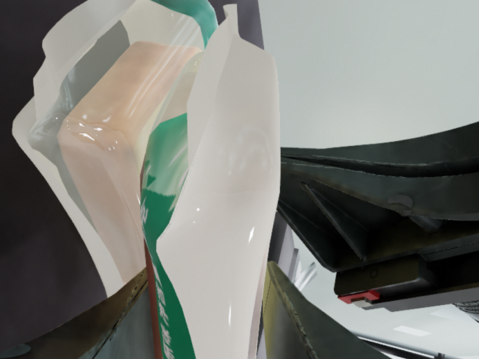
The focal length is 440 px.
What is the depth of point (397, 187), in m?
0.185
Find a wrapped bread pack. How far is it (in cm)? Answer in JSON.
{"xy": [220, 270], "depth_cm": 9.4}
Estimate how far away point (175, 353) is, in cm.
11.4
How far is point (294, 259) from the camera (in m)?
1.136
